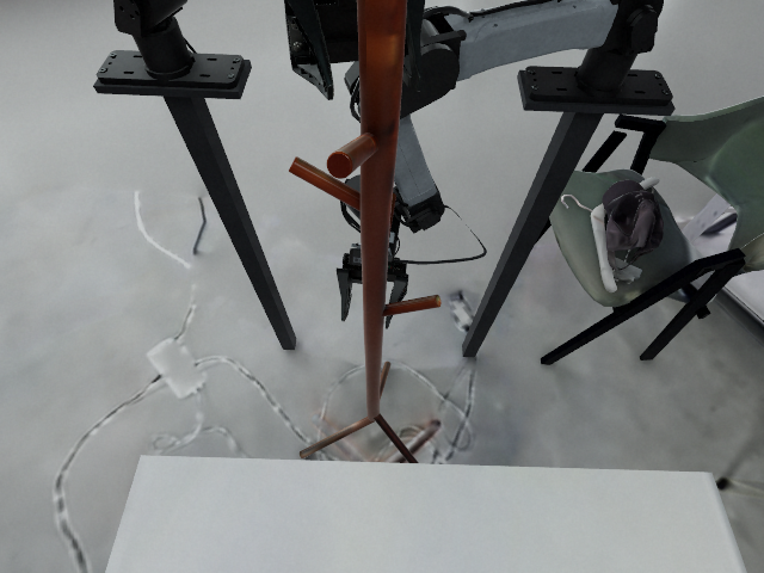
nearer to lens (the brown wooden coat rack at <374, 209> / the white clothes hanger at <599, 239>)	brown wooden coat rack
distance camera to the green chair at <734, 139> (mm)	1116
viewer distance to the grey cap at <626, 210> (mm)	1132
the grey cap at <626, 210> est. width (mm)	152
